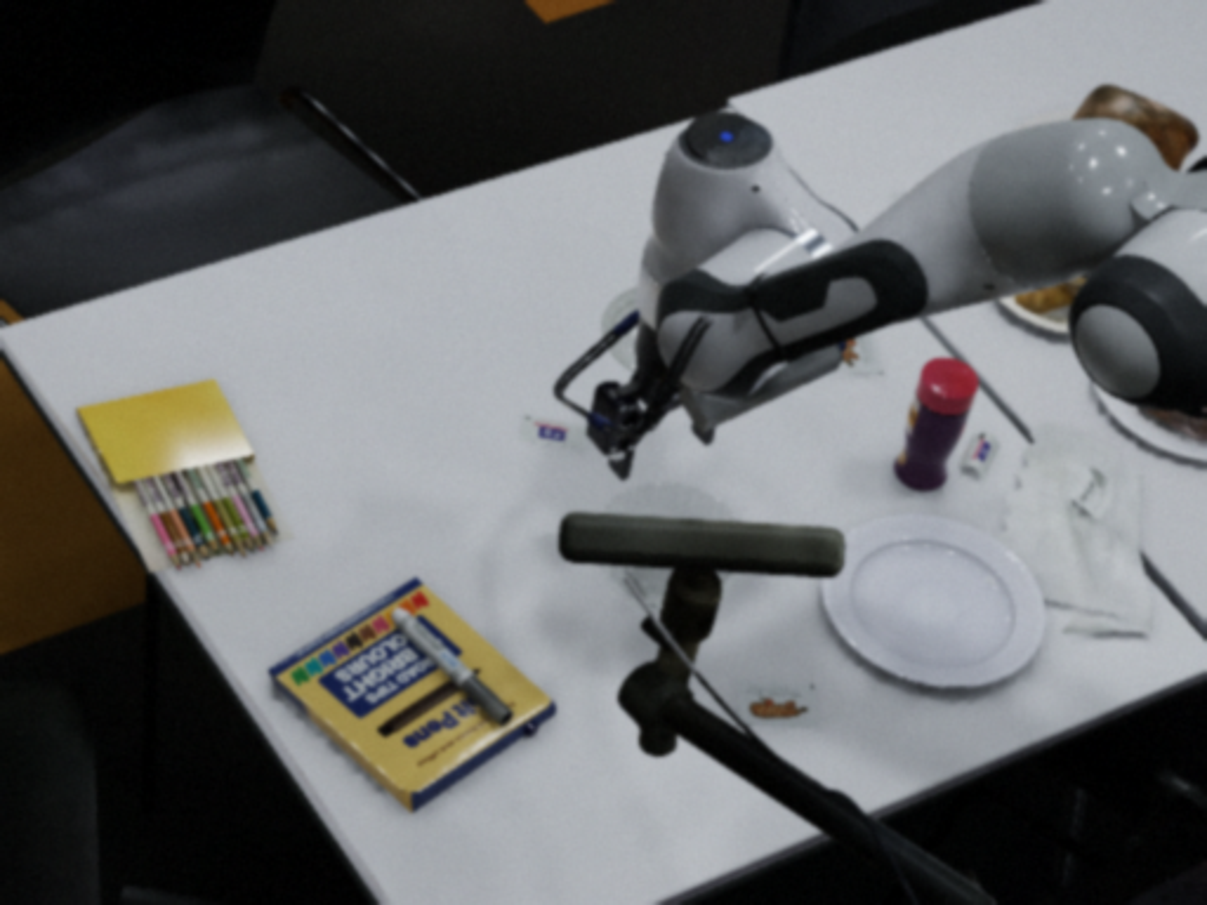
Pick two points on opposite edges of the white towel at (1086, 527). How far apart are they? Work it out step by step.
Physical size ≈ 12.0 cm
Endpoints: (1007, 527), (1140, 527)
Size in pixels = 1140 - 1007 = 133 px
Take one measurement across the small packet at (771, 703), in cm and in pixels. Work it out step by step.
Physical size ≈ 6.3 cm
Endpoints: (738, 701), (815, 706)
Size in pixels = √((815 - 738)² + (706 - 701)²) = 77 px
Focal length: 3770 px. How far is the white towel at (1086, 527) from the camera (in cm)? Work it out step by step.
Depth = focal length · physical size / size in pixels = 3770 · 12.0 / 133 = 340.2 cm
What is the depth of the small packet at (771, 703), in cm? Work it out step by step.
Depth = focal length · physical size / size in pixels = 3770 · 6.3 / 77 = 308.5 cm
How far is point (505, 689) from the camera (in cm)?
297.4
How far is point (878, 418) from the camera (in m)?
3.278
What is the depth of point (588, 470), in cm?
317.8
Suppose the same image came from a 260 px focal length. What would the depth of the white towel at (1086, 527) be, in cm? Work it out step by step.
Depth = focal length · physical size / size in pixels = 260 · 12.0 / 133 = 23.5 cm
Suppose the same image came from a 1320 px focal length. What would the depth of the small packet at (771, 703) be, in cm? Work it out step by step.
Depth = focal length · physical size / size in pixels = 1320 · 6.3 / 77 = 108.0 cm
